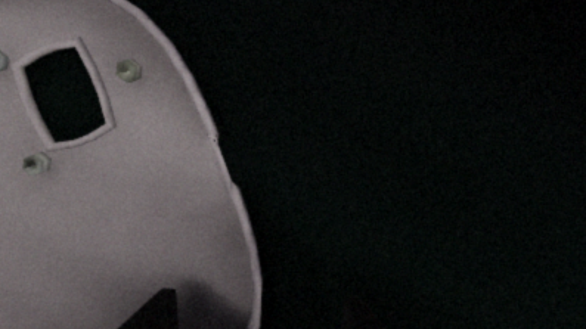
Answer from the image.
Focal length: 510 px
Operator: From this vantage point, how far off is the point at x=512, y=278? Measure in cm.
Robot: 12.3
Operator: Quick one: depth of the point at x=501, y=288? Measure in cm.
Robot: 12.4
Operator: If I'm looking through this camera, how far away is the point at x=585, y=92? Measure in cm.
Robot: 11.7
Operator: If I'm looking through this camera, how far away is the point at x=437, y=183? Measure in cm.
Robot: 11.9
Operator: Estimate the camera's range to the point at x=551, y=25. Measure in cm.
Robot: 11.5
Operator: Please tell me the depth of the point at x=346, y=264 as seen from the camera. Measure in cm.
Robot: 12.1
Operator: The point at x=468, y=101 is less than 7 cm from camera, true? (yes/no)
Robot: No
